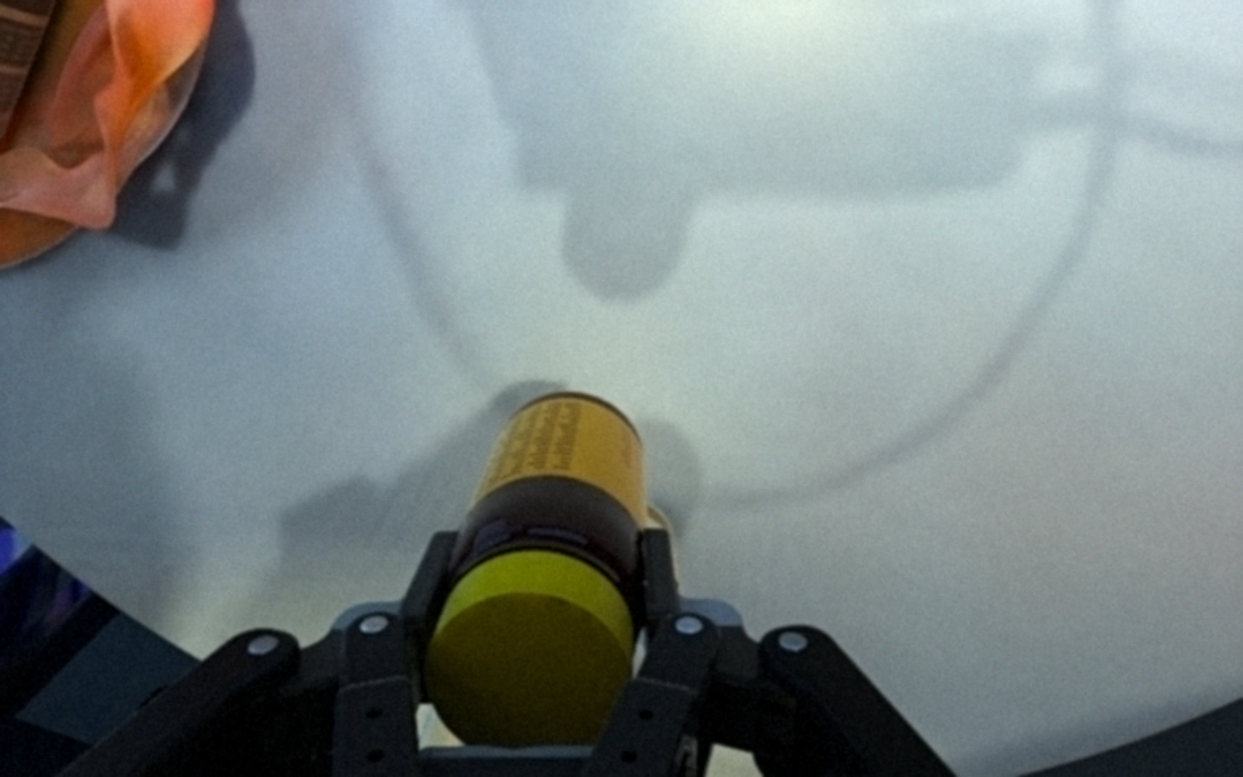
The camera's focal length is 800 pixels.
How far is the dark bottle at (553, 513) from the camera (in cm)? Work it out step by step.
Physical size ≈ 4.1 cm
Edges: (474, 496), (642, 532)
Size in pixels = √((642 − 474)² + (532 − 496)²) = 172 px
Depth = focal length × physical size / size in pixels = 800 × 4.1 / 172 = 19.1 cm
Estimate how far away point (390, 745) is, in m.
0.115
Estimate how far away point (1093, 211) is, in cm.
32.9
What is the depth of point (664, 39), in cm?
31.0
